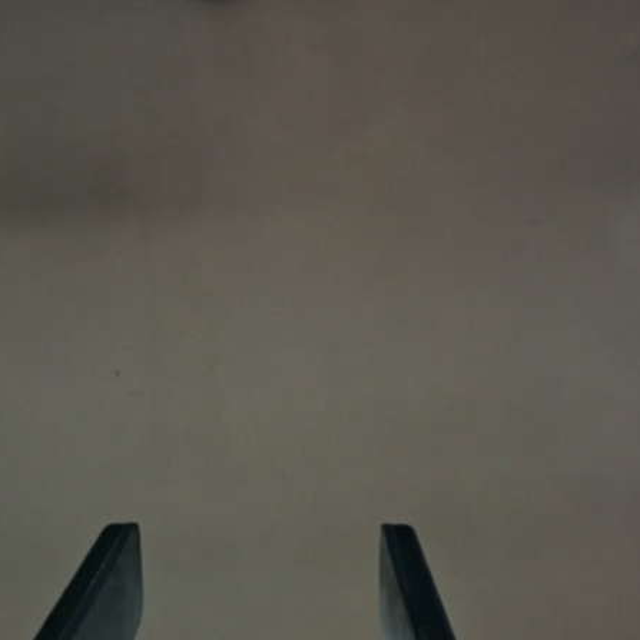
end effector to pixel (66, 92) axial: 0.346 m
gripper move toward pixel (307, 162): Right by 0.019 m; up by 0.128 m; forward by 0.340 m
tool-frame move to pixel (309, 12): Right by 0.021 m; up by 0.250 m; forward by 0.342 m
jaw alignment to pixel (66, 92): Left by 0.189 m; up by 0.187 m
